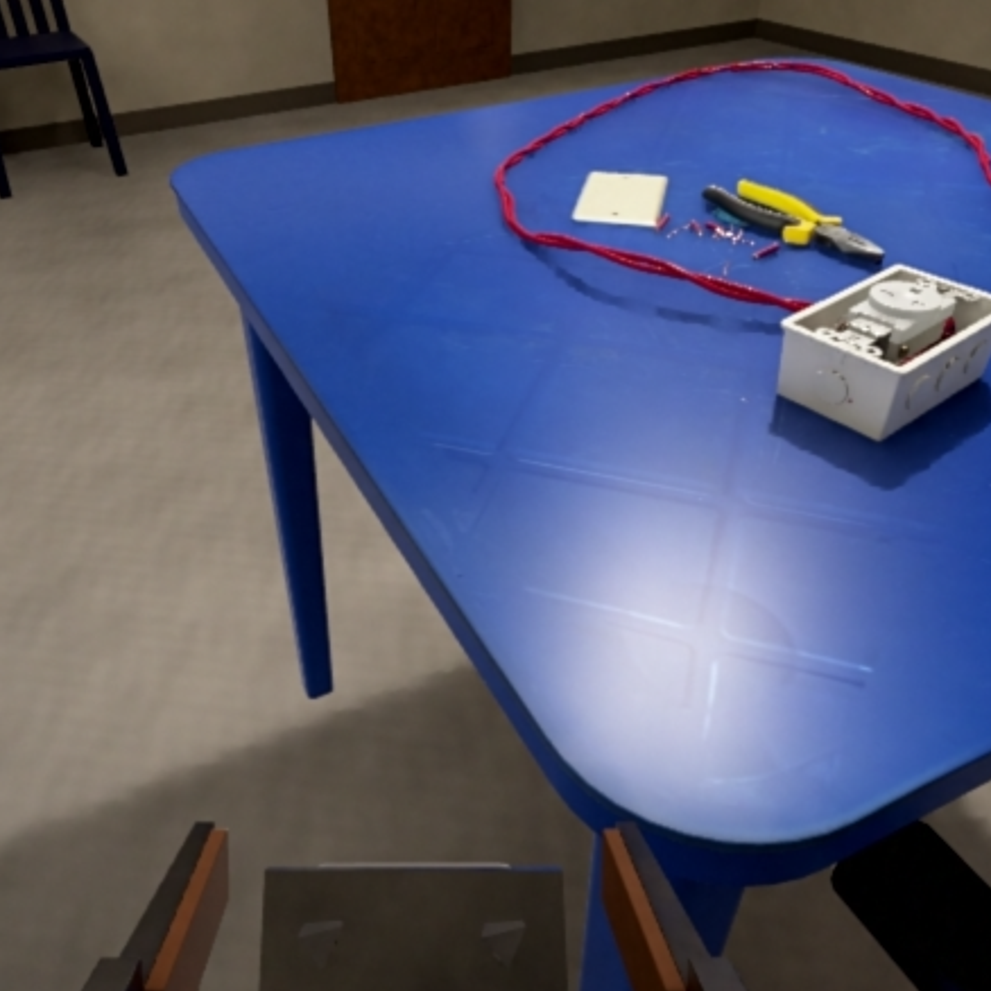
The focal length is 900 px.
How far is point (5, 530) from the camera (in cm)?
161.2
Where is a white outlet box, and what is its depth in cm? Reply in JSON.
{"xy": [885, 401], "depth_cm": 44.3}
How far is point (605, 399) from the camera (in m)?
0.501
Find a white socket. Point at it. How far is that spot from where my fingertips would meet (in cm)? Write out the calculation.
Where the fingertips would meet: pixel (415, 862), depth ~ 18.0 cm
White socket: pixel (892, 317), depth ~ 46.2 cm
Ahead = object depth - fingertip depth = 46.2 - 18.0 = 28.2 cm
Right of the fingertips ~ 24.5 cm
Down from the fingertips ~ -15.0 cm
Total distance = sqrt(ahead**2 + right**2 + down**2) = sqrt(28.2**2 + 24.5**2 + (-15.0)**2) = 40.3 cm
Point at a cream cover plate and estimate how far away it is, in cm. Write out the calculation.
Pixel: (645, 195)
Edge pixels: (579, 196), (662, 202)
Size in pixels = sqrt((662 - 579)**2 + (202 - 196)**2) = 83 px
Real size ~ 6.7 cm
Depth = focal length * real size / size in pixels = 900 * 6.7 / 83 = 72.7 cm
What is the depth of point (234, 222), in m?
0.745
